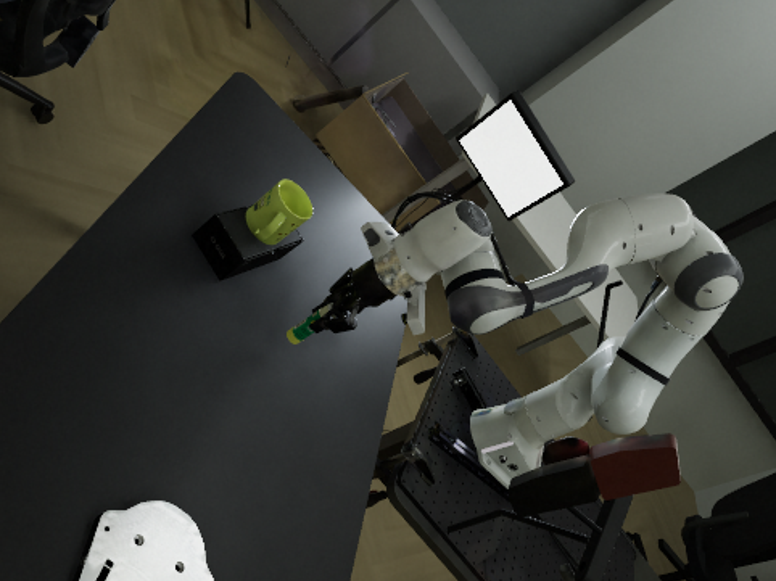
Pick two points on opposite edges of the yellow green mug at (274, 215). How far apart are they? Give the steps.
Actual size: about 12.7 cm
Endpoints: (252, 233), (305, 191)
Apparent size = sqrt((305 - 252)^2 + (233 - 191)^2) = 68 px
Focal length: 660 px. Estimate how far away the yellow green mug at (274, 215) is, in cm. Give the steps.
Depth = focal length * actual size / apparent size = 660 * 12.7 / 68 = 123.3 cm
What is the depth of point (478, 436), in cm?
150.4
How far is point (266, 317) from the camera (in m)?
1.271
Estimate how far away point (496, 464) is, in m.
1.516
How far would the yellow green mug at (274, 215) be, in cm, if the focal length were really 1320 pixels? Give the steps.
Depth = focal length * actual size / apparent size = 1320 * 12.7 / 68 = 246.5 cm
